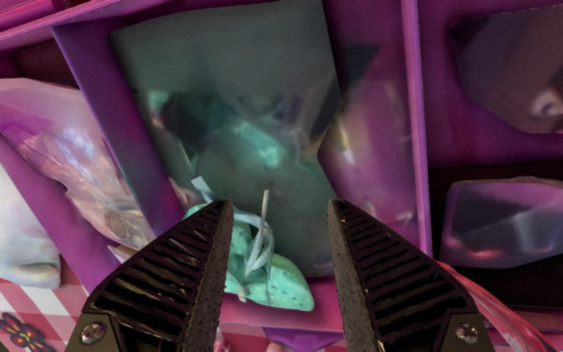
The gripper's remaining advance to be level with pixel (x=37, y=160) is 6.6 cm.
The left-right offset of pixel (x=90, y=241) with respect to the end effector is 12.7 cm to the left.
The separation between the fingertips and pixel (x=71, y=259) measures 16.8 cm.
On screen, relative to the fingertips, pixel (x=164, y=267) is lower.
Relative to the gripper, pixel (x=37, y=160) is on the left.
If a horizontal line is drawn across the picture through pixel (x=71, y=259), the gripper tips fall above it.
